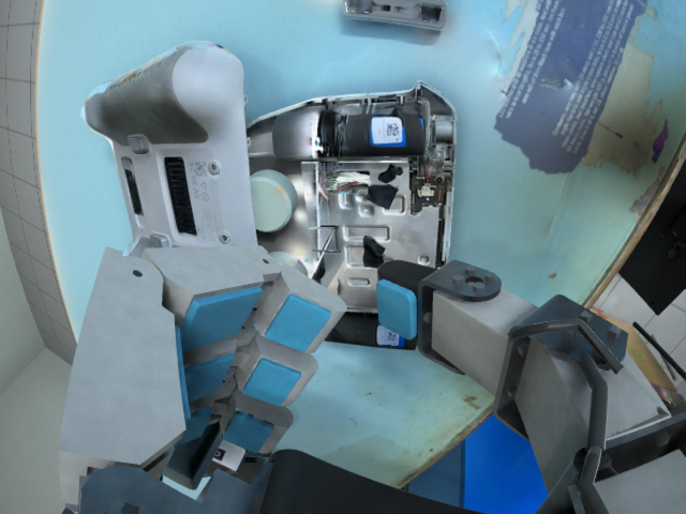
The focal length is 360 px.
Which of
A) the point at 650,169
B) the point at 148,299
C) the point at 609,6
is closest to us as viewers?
the point at 148,299

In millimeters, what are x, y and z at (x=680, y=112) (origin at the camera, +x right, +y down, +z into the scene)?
(191, -81, 125)

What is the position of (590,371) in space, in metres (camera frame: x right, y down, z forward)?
(0.056, 0.026, 0.064)

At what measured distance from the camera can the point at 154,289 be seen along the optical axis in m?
0.082

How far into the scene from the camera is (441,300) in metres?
0.117

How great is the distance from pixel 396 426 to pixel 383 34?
0.308 meters

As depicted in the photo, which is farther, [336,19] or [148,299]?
[336,19]

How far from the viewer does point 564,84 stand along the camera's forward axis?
14.2 centimetres

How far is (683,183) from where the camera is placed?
0.524 meters

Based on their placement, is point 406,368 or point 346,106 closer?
point 346,106

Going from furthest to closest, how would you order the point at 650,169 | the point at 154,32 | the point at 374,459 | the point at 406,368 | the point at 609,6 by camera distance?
the point at 374,459, the point at 406,368, the point at 154,32, the point at 650,169, the point at 609,6

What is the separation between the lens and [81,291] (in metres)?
0.316

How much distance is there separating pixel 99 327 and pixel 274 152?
0.399ft

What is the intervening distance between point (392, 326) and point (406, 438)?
230 mm

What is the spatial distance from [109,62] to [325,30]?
6.09 inches

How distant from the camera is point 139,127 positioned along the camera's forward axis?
0.168 metres

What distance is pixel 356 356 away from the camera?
264mm

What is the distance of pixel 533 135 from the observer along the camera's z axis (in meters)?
0.160

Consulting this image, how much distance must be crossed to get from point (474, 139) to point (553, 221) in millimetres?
67

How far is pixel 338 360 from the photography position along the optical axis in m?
0.270

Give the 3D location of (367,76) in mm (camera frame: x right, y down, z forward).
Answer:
(12, -91, 165)

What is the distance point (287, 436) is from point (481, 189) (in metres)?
0.319

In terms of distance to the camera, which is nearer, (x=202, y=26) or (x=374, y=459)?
(x=202, y=26)
